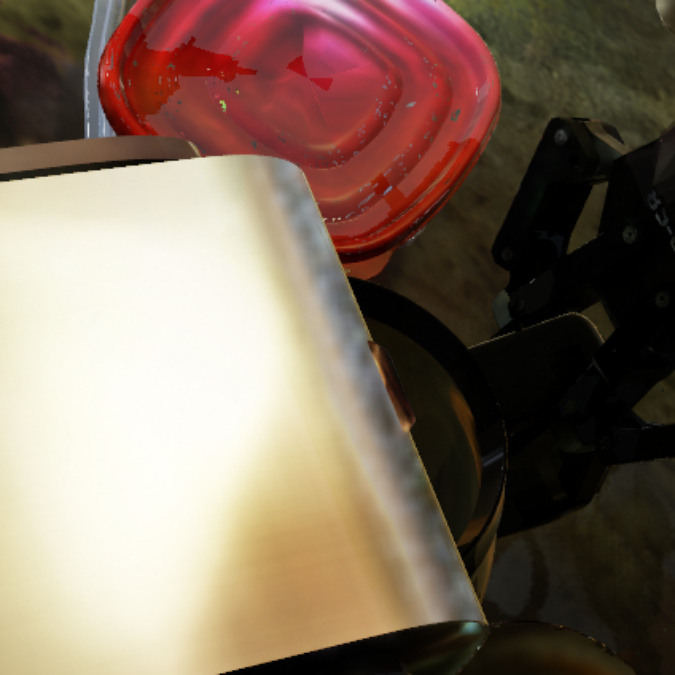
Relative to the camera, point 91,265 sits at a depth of 66.9cm.
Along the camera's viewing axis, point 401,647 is 66.6cm out.
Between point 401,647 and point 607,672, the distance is 34.9cm.
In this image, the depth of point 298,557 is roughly 64.7cm.
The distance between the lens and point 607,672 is 99.7cm.
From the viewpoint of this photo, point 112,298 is 66.6cm away.
